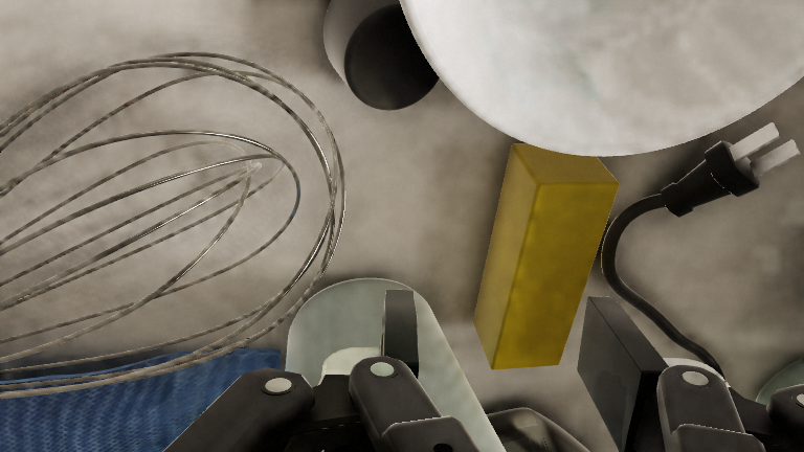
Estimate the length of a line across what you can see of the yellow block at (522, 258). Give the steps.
Physical size ≈ 3.7 cm
Edges: (487, 250), (589, 273)
Apparent size = √((589 - 487)² + (273 - 250)²) = 105 px
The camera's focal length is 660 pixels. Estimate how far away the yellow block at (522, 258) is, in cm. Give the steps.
Distance = focal length · physical size / apparent size = 660 · 3.7 / 105 = 23.3 cm
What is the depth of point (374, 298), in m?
0.230
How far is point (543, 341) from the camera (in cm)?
24.2
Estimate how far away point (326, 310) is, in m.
0.229
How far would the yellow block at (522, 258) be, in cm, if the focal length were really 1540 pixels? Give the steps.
Distance = focal length · physical size / apparent size = 1540 · 3.7 / 105 = 54.3 cm
